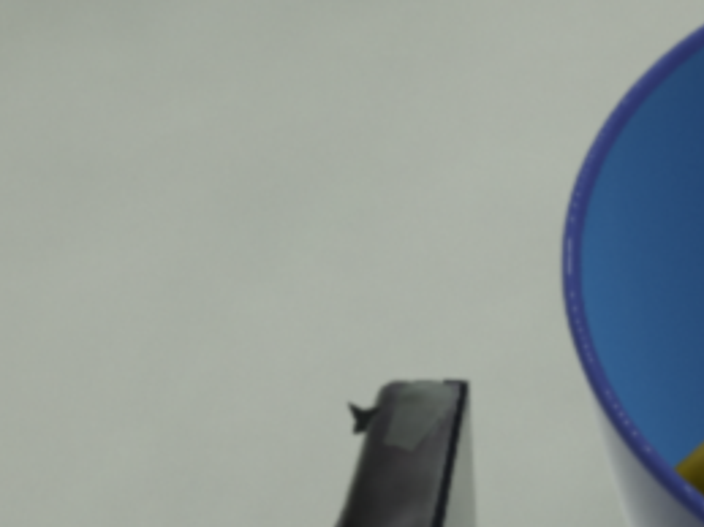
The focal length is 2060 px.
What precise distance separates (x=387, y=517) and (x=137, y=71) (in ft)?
0.634

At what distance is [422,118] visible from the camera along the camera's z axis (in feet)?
0.998

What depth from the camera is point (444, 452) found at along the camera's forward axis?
0.475 ft

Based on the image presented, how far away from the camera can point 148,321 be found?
283mm

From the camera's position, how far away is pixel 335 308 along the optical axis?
0.918 feet

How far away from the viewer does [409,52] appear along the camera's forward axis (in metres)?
0.315

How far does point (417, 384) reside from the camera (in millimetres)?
154

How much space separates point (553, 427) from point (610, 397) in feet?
0.336

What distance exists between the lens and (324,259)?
0.287 m

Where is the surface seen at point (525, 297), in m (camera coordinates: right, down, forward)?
(0.023, 0.005, 0.276)

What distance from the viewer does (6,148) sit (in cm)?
31.2

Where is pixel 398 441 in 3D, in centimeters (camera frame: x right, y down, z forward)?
(0.3, 1.3, 14.6)

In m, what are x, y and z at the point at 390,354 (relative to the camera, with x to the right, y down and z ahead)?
(0.005, 0.012, 0.273)

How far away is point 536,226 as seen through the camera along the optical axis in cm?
28.5
